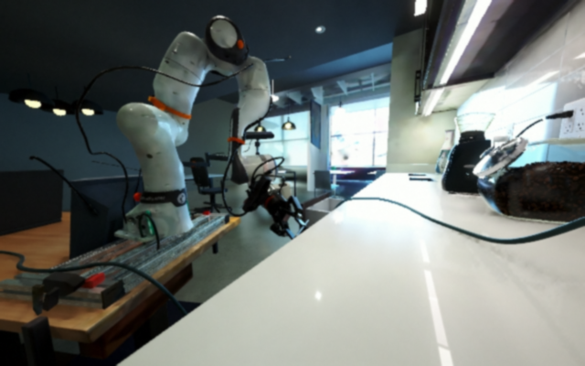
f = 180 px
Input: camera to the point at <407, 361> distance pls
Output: 5.4 in
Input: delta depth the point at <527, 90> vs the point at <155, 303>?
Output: 11.9 in
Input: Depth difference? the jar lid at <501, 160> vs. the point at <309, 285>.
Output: 9.1 in
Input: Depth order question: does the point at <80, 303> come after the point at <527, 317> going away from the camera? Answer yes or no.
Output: yes
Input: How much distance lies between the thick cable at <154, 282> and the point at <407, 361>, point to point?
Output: 19.8 in
